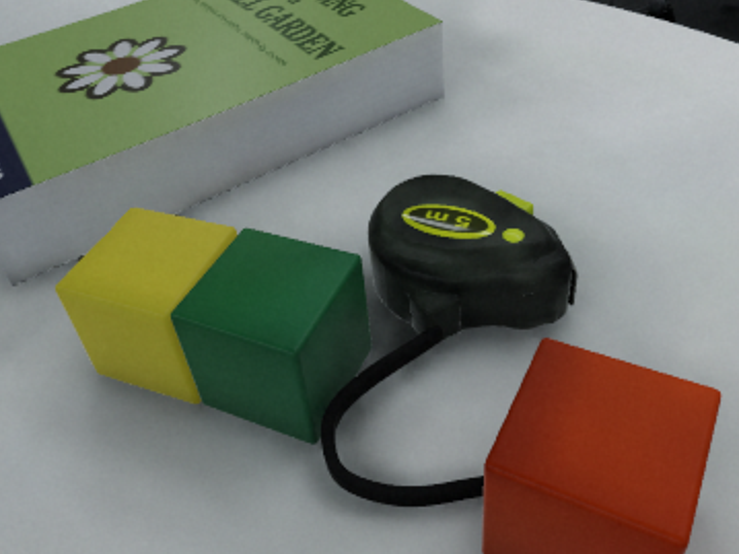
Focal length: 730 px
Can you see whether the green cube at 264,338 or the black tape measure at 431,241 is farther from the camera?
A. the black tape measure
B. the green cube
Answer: A
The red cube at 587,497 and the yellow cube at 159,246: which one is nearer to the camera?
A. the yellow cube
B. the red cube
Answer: B
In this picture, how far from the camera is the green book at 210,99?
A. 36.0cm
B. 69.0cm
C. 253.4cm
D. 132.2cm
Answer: A
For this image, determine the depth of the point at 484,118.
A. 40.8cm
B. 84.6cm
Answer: A
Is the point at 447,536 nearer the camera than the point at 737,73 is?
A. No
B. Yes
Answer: B
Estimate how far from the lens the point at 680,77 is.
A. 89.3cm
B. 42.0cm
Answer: B
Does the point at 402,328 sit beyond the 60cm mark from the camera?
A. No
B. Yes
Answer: A
